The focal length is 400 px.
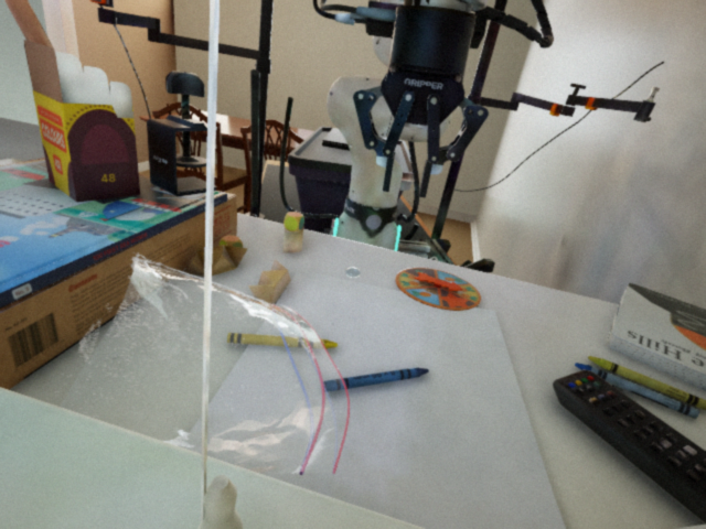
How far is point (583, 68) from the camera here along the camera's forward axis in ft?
5.906

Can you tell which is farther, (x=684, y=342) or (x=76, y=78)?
(x=684, y=342)

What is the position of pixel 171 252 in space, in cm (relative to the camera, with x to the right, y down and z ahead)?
(-17.0, -1.1, 37.5)

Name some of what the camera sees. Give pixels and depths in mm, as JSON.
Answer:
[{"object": "book", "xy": [646, 321], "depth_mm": 432}, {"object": "black remote", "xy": [686, 485], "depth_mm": 237}, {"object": "colourful disc", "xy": [440, 294], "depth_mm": 438}, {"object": "black clamp", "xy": [160, 169], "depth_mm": 415}, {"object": "open crayon box", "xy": [99, 118], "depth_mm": 352}, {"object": "pale blue crayon", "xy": [633, 389], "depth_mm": 335}]

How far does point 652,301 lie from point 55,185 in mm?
667

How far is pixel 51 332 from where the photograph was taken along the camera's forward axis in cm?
26.4

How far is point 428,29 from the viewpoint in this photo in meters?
0.352

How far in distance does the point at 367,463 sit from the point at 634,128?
1.314 metres

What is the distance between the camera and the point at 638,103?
0.828 metres

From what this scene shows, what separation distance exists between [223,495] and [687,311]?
567mm

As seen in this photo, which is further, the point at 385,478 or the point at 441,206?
the point at 441,206

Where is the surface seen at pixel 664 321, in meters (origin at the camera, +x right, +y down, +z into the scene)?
(0.341, 0.062, 0.439)

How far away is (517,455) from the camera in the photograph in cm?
25.8

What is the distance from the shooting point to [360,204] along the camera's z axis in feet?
2.841

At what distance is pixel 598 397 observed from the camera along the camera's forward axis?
0.976 ft

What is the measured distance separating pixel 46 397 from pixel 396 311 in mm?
277

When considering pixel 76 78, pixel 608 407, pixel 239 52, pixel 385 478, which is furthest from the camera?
pixel 239 52

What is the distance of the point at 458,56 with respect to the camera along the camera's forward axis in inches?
14.48
